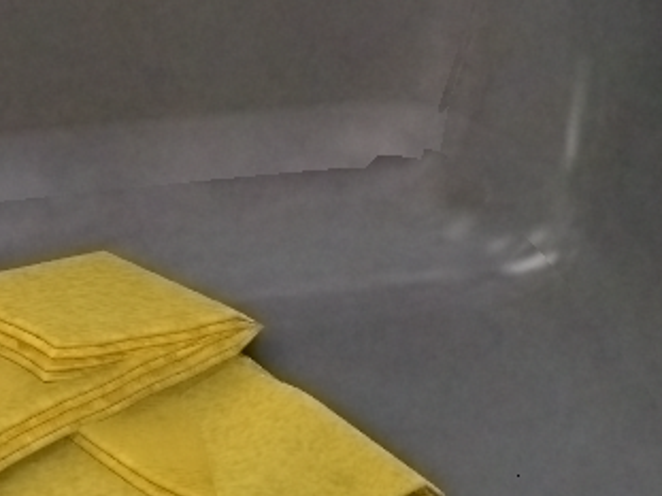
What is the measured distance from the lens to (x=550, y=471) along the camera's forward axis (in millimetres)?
248

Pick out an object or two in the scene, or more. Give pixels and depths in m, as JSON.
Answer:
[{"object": "yellow cloth", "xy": [143, 490], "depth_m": 0.227}]

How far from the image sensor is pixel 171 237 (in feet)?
0.93

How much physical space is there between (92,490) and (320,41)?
3.58 inches

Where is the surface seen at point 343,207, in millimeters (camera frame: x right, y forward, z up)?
(2, 294, 7)

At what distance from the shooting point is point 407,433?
0.25 meters

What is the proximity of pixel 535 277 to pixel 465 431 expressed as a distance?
3.6cm

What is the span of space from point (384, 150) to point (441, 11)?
2.6 cm

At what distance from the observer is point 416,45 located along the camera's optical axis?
29.1 centimetres

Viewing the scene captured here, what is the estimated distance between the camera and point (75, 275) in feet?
0.83

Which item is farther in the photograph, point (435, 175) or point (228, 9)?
point (435, 175)

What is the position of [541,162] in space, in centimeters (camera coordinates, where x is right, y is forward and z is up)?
(3.2, 28.6, 1.3)

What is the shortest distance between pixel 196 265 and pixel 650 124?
7.0 cm

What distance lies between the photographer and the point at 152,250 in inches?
11.07

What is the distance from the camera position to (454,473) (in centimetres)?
24.6

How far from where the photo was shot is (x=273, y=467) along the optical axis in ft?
0.75
